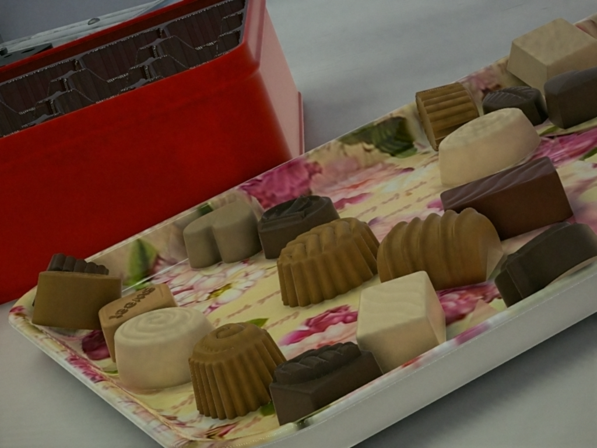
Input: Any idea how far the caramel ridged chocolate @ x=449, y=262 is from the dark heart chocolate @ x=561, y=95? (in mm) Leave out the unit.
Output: 125
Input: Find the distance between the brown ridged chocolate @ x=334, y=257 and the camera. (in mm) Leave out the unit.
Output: 489
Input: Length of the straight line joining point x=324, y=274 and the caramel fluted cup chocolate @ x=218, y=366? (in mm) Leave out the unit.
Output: 69
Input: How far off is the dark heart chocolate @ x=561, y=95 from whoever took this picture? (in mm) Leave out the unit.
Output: 561
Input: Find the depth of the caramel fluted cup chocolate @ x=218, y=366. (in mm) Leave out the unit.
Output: 429
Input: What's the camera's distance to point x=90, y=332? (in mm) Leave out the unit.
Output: 543
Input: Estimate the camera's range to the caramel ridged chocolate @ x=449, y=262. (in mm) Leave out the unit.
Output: 459
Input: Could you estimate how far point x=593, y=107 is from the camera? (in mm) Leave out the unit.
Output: 563
